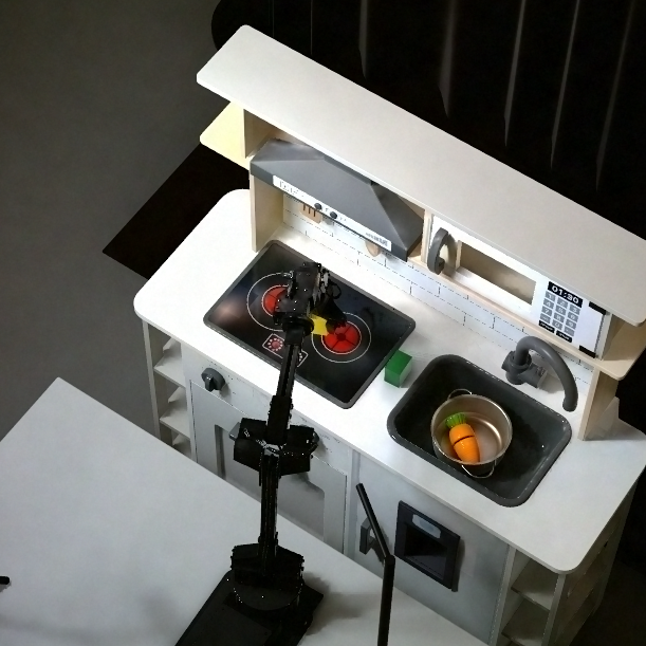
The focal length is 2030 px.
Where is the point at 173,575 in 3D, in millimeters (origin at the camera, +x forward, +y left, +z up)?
(3014, 221, -375)

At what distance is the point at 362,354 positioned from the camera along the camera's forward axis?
3083 mm

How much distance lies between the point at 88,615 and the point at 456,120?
4.768ft

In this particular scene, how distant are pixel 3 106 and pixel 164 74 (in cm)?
32.7

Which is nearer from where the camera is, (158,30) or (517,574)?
(517,574)

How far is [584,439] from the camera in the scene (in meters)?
3.011

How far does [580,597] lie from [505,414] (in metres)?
0.401

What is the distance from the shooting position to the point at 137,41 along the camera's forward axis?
413.1 cm

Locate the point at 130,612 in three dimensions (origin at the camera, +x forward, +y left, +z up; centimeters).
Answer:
(298.1, 28.2, -42.5)

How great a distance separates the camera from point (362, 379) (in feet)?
10.040

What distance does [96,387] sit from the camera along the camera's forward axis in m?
3.693

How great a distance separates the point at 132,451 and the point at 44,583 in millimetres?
251

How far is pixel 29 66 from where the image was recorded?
161.16 inches

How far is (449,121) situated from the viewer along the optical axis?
158.42 inches

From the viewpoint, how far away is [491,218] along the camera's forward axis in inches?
107.77

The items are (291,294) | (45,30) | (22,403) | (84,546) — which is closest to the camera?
(291,294)

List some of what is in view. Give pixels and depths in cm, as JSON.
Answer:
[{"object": "tap spout", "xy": [552, 358], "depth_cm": 292.4}, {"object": "green block", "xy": [398, 365], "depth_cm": 303.4}, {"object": "microwave door", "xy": [463, 254], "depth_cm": 280.4}]

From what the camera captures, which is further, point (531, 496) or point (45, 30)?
point (45, 30)
